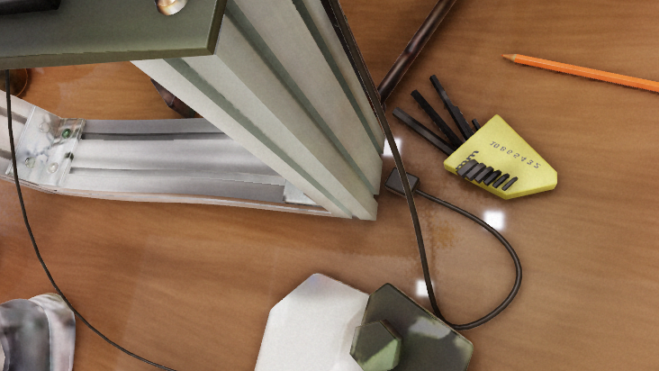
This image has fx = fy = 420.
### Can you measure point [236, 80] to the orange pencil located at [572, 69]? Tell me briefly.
Best guess: 317 mm.

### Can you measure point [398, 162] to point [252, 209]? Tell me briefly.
Best guess: 193 mm.

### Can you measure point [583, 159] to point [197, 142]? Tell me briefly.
Best guess: 348 mm.

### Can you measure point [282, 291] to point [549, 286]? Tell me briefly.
Best guess: 222 mm.

